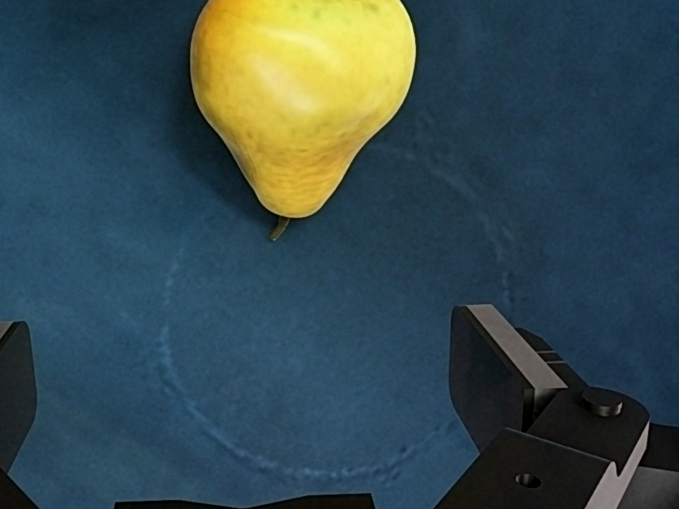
Test item: indicate whether the yellow fruit at (329, 62) is located left or right of the gripper. Format: JSON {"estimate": "right"}
Where along the depth axis is the yellow fruit at (329, 62), counting from the camera, in cm? No need to be exact. Format: JSON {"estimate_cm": 21}
Could you work out how far sideways the hand needs to shift to line up with the point at (668, 292), in cm? No need to be exact. Format: JSON Use signs: + is left. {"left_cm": -19}
I'd like to know the vertical offset, gripper frame, from my fingers' line to the yellow fruit at (329, 62). Use cm. No need to be exact. Format: JSON Positive means down. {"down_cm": -5}
